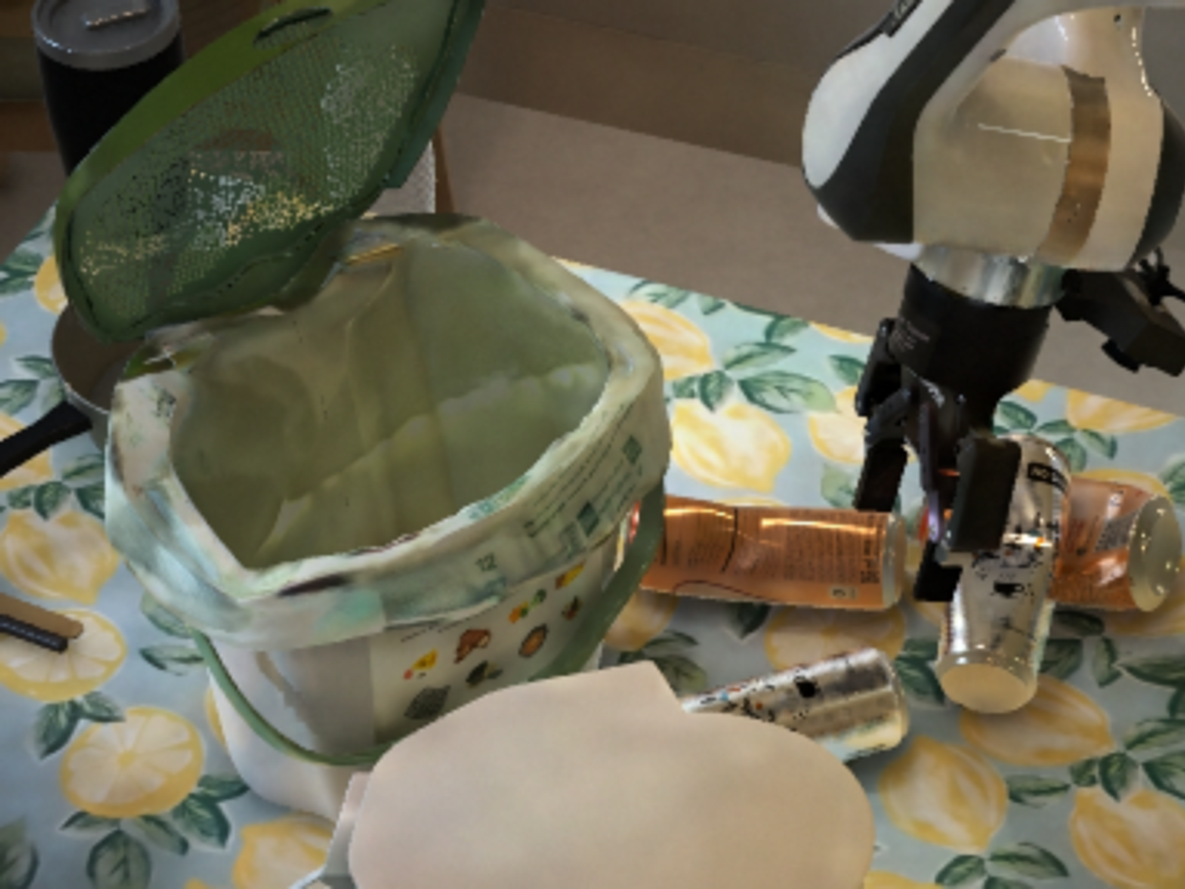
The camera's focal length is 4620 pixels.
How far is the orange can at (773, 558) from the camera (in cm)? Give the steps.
True size ≈ 5.5 cm
Edges: (770, 604), (777, 506)
Size in the image = √((777 - 770)² + (604 - 506)²) = 98 px
Depth = focal length × true size / size in the image = 4620 × 5.5 / 98 = 259.3 cm
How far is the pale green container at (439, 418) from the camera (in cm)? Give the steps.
True size ≈ 30.0 cm
Edges: (142, 583), (615, 302)
Size in the image = √((615 - 142)² + (583 - 302)²) = 550 px
Depth = focal length × true size / size in the image = 4620 × 30.0 / 550 = 252.0 cm
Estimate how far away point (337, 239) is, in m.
2.466
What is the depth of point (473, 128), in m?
4.171
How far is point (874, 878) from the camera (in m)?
2.433
